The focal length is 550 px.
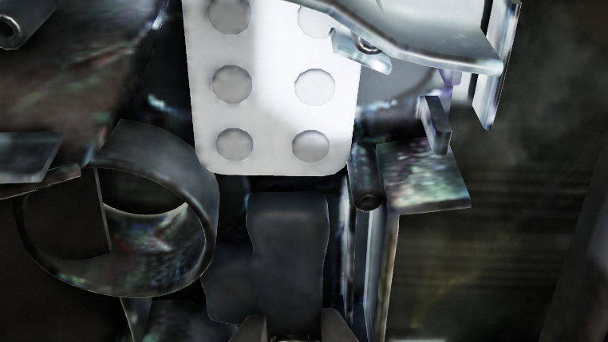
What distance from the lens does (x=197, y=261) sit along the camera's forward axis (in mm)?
92

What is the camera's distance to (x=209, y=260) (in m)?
0.09

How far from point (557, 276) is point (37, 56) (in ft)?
0.35

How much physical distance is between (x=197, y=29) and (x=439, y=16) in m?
0.03

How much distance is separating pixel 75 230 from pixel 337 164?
4.5cm

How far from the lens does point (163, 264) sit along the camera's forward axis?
99 millimetres

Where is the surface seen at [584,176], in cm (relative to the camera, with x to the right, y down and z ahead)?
(5.1, 0.1, 10.1)

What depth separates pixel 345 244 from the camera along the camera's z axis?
0.10 m

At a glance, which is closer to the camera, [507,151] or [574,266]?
[574,266]

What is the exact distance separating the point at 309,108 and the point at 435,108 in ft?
0.06

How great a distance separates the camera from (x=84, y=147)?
0.252ft

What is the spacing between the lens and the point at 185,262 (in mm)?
96

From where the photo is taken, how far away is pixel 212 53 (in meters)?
0.07

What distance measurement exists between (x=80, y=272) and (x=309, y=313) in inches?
1.68

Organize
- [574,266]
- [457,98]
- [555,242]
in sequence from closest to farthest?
[574,266], [457,98], [555,242]

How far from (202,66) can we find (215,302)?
0.163 ft

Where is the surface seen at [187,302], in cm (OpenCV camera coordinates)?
(-2.4, 2.7, 11.4)

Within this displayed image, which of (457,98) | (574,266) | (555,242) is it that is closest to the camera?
(574,266)

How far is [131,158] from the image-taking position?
0.256 feet

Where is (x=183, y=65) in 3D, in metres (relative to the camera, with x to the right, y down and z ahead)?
(-0.017, -0.015, 0.080)

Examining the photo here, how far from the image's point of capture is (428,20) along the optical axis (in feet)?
0.22

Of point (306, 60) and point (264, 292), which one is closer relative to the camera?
point (306, 60)

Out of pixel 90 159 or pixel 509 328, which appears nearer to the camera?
pixel 90 159
